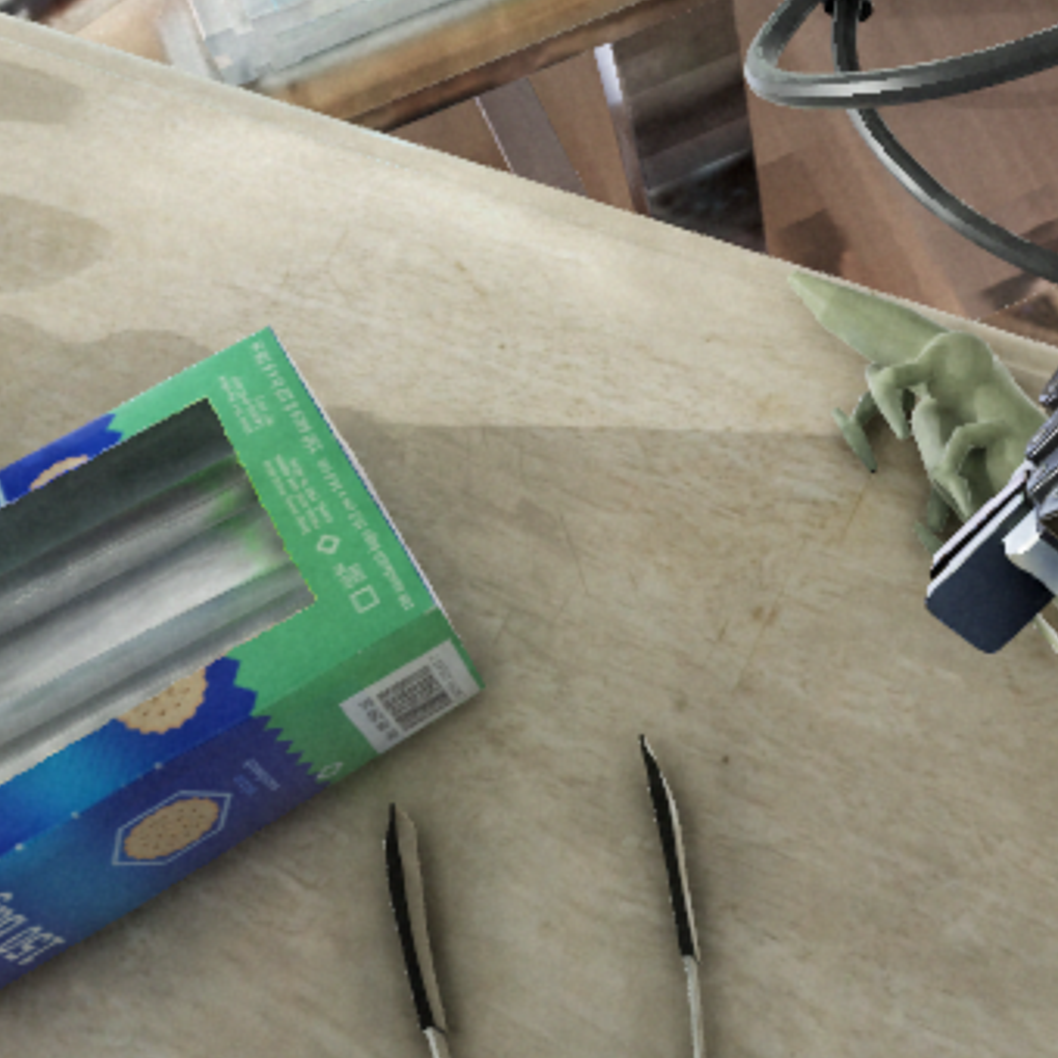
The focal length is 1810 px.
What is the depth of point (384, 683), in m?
0.58
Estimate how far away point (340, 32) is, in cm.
93.8
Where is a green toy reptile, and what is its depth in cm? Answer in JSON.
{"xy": [997, 424], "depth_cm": 62.0}
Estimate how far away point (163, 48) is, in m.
0.95
